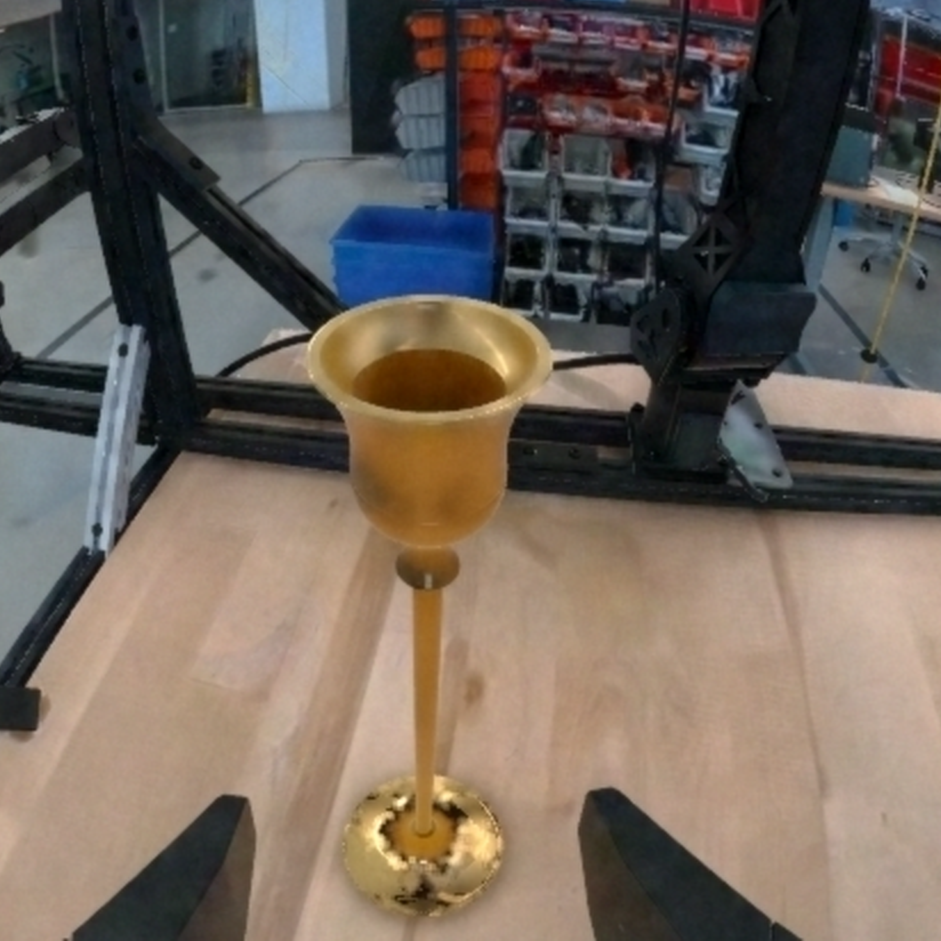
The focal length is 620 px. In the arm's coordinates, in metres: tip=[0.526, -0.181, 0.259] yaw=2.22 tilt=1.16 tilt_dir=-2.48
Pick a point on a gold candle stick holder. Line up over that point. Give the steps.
Gold candle stick holder: at (419, 444)
Spot straight below the gripper: below the picture
Gap right in the picture ≈ 0.001 m
Gap up in the picture ≈ 0.032 m
Picture right, in the arm's axes = (cos(yaw), sin(yaw)) = (cos(2.22), sin(2.22)) = (-0.605, 0.797)
Picture up, in the arm's axes = (-sin(yaw), cos(yaw)) = (-0.797, -0.605)
Move = gap right × picture right + gap up × picture up = 0.001 × (-0.605, 0.797) + 0.032 × (-0.797, -0.605) = (-0.026, -0.019) m
Target = tip + move = (0.526, -0.181) + (-0.026, -0.019) = (0.500, -0.200) m
Distance to move = √((-0.026)² + (-0.019)²) = 0.032 m
Lined up to begin with (within 0.02 m)? 0.032 ≥ 0.02, so no
